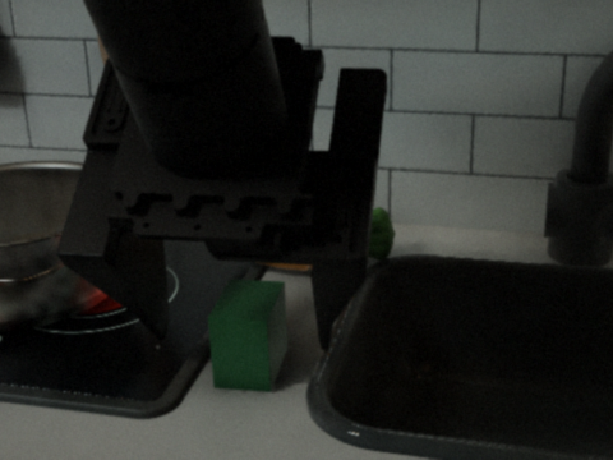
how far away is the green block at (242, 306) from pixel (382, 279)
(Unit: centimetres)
12.2 centimeters
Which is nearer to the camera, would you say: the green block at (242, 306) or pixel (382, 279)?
the green block at (242, 306)
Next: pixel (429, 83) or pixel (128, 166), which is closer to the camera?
pixel (128, 166)
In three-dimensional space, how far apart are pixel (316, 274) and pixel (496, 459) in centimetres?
10.2 centimeters
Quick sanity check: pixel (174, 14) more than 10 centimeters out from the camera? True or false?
true
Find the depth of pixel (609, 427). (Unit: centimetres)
48.6 centimeters
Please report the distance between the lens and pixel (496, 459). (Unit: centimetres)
36.8 centimeters
